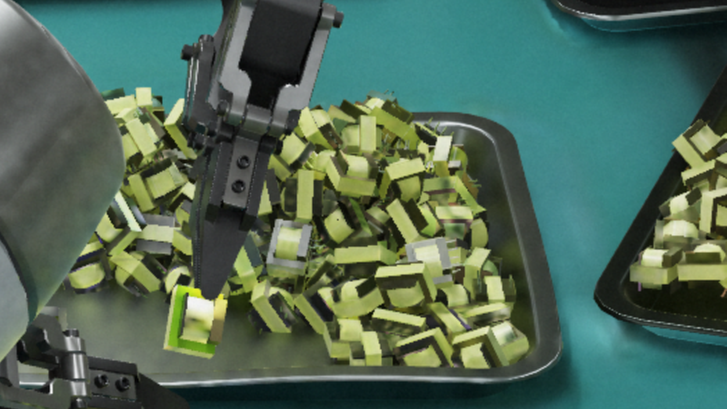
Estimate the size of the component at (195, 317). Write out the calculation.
Actual size ~ 2.4 cm
Endpoints: (190, 354), (200, 292)
Apparent size = sqrt((200 - 190)**2 + (354 - 292)**2) = 63 px
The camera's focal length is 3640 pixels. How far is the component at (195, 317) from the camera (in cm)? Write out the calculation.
Distance = focal length * actual size / apparent size = 3640 * 2.4 / 63 = 138.7 cm
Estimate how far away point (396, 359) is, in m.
1.694
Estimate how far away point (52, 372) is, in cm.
131.4
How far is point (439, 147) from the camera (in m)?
1.841
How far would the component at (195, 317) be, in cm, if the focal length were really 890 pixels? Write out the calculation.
Distance = focal length * actual size / apparent size = 890 * 2.4 / 63 = 33.9 cm
